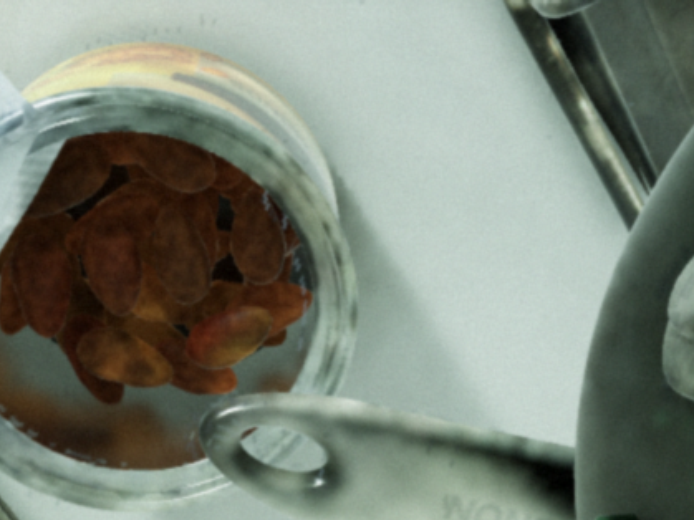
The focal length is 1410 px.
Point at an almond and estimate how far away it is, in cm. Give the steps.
Pixel: (101, 346)
Edges: (78, 344), (173, 371)
Apparent size = sqrt((173 - 78)^2 + (371 - 344)^2) = 99 px
Actual size: about 2.1 cm
Depth = focal length * actual size / apparent size = 1410 * 2.1 / 99 = 29.9 cm
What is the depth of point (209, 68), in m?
0.295
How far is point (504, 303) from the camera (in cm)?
34.6
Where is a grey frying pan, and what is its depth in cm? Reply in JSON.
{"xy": [494, 514], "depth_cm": 23.9}
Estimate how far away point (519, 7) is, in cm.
31.1
